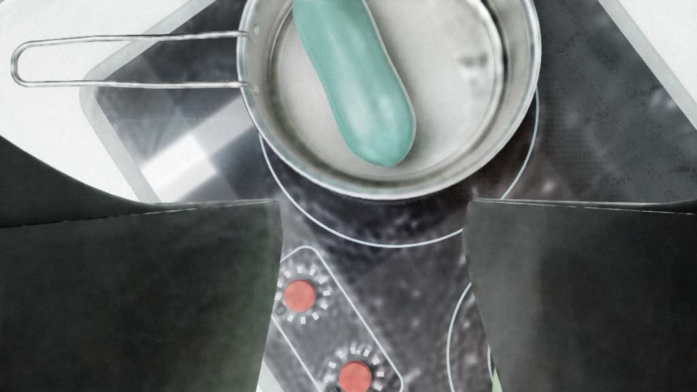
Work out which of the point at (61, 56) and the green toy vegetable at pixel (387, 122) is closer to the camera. The green toy vegetable at pixel (387, 122).
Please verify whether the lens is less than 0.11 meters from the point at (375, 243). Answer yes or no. No.
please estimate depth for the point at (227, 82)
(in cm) Approx. 17.7 centimeters.
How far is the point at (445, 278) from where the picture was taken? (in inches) Approx. 7.7 inches.
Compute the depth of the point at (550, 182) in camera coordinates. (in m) Approx. 0.196 meters.
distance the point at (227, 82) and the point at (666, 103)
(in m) Approx. 0.159 meters.
